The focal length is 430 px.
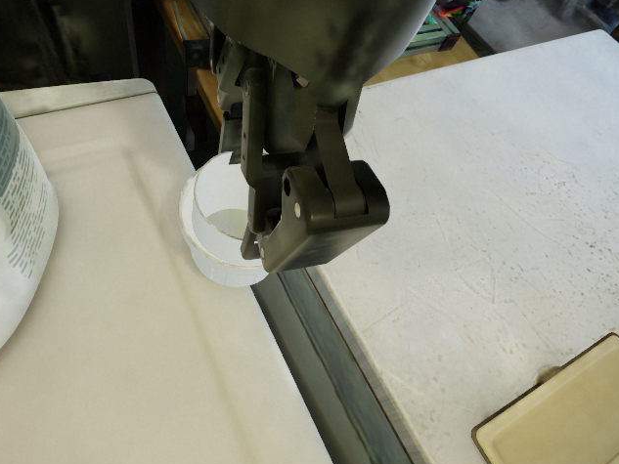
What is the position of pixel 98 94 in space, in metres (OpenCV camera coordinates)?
(-0.187, -0.122, 0.366)

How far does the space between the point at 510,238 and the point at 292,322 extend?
0.916ft

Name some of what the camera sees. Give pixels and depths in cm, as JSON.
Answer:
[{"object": "appliance", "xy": [21, 101], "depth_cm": 34.4}, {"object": "beige rectangular slab", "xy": [569, 411], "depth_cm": 41.9}]

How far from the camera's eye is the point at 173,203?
33.0cm

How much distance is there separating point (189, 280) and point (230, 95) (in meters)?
0.157

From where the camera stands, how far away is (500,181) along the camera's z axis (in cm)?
55.6

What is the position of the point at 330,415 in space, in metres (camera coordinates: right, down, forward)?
(0.025, 0.229, 0.539)

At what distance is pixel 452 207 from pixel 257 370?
329 mm

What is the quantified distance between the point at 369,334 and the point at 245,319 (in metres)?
0.152

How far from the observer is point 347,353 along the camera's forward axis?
434mm

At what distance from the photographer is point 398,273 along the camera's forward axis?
44.9 centimetres

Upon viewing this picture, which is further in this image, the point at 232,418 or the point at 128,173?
the point at 128,173

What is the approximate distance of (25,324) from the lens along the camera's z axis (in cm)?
26.5

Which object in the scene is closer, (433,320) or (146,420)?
(146,420)

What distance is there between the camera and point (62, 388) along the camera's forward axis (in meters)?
0.253

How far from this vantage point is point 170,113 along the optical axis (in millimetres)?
1663

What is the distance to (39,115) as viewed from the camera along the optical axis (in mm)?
341
